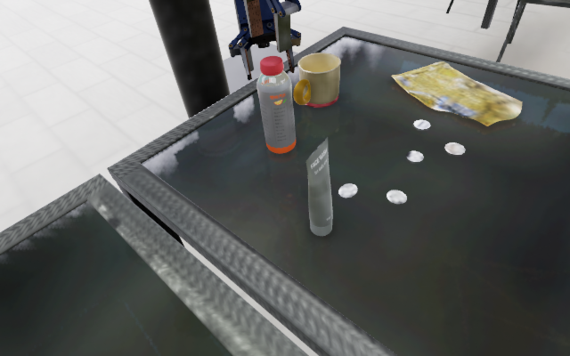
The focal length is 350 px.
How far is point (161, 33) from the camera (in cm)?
96.3
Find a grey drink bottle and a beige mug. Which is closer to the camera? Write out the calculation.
Grey drink bottle: at (283, 140), depth ≈ 63.9 cm
Beige mug: at (313, 82), depth ≈ 73.2 cm
Depths: 63.9 < 73.2
Closer: grey drink bottle
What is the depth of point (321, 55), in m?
0.776
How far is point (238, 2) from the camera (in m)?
0.659
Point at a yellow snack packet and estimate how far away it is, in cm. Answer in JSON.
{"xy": [444, 91], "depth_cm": 74.8}
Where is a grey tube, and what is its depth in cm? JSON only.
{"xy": [321, 176], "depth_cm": 44.3}
